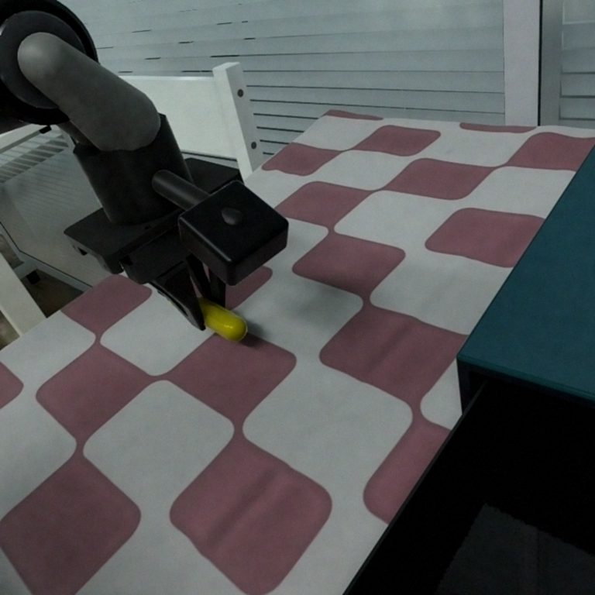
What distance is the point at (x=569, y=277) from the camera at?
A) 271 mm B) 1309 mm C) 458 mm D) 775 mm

A)

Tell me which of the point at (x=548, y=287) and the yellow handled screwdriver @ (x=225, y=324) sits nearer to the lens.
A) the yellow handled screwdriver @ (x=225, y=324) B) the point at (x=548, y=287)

B)

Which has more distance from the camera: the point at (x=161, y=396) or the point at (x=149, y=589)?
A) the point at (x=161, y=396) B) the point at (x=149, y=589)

A)

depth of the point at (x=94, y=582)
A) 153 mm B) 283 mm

B)

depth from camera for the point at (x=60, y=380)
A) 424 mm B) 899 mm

A)

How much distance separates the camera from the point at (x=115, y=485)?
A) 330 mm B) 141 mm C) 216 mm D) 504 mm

A)

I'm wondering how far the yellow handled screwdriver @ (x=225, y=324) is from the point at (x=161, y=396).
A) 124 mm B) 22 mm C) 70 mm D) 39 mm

C)

